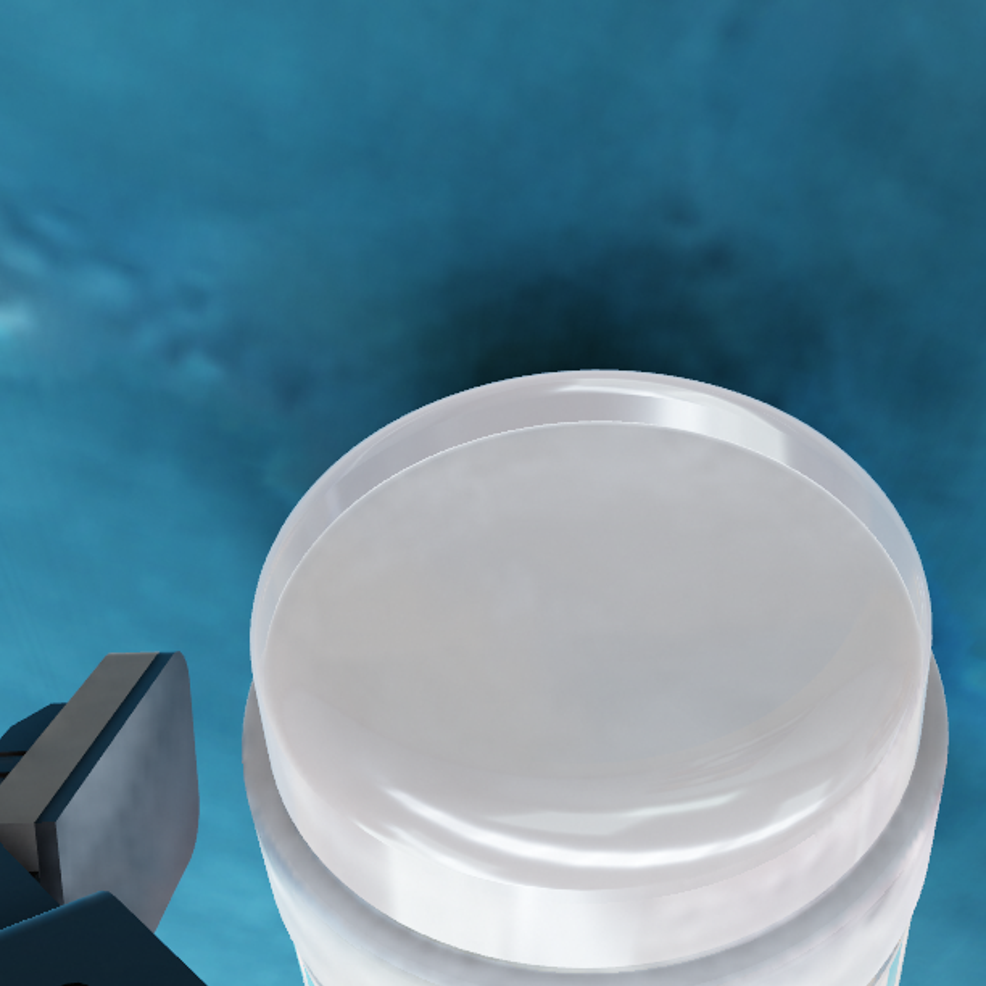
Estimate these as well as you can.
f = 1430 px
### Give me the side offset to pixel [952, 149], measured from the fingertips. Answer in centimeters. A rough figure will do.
right by 4

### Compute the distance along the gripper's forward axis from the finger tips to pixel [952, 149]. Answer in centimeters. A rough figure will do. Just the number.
1

